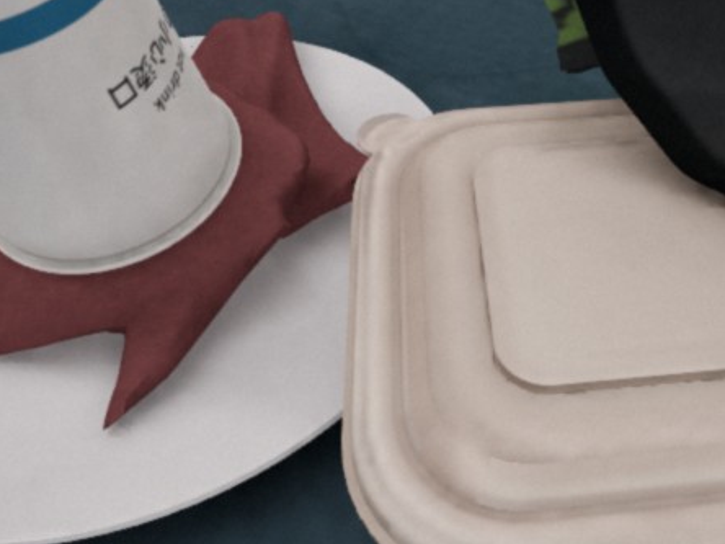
Q: Which of these is closer to the viewer: the surface at (458,265) or the surface at (237,44)?
A: surface at (458,265)
Q: depth of the surface at (262,62)
(in meters)
A: 0.286
Q: Which object, the surface at (177,167) or the surface at (573,410), has more distance to the camera?
A: surface at (177,167)
Q: Is the gap between the camera and the surface at (85,316) smaller than 0.4 m? Yes or no?
A: yes
Q: Determine whether the surface at (637,66) is positioned at a distance of less than 0.27 m from the camera. Yes or no?
A: yes
